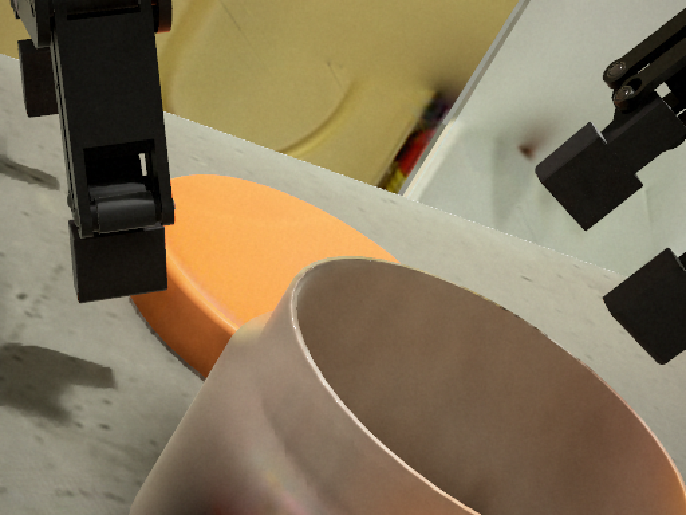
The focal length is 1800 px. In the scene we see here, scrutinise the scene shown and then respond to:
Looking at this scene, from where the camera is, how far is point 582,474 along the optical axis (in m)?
0.352

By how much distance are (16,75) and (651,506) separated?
0.746 ft

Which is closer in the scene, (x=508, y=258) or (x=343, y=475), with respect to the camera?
(x=343, y=475)

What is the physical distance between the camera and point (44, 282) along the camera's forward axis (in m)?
0.398

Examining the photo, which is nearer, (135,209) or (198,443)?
(198,443)

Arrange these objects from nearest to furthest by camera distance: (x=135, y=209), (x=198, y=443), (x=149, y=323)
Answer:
(x=198, y=443) < (x=135, y=209) < (x=149, y=323)

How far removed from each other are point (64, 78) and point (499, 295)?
0.222 meters

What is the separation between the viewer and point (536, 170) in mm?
411

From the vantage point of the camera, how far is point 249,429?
29.7cm

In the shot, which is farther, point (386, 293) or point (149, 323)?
point (149, 323)

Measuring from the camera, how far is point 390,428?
366mm

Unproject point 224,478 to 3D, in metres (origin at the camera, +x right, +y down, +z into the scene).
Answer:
(-0.020, 0.037, 0.299)

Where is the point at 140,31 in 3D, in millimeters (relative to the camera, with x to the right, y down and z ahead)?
(-37, -42, 332)

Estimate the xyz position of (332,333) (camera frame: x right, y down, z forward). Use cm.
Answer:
(-0.2, 1.5, 34.8)

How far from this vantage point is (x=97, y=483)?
1.132ft

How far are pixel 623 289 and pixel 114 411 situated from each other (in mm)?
107

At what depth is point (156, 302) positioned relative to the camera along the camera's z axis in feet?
1.326

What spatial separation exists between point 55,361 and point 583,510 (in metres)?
0.112

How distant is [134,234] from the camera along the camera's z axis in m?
0.359

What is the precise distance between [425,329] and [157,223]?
0.058 m

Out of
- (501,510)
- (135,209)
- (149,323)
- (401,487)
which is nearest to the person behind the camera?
(401,487)

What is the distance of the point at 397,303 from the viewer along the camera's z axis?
351mm
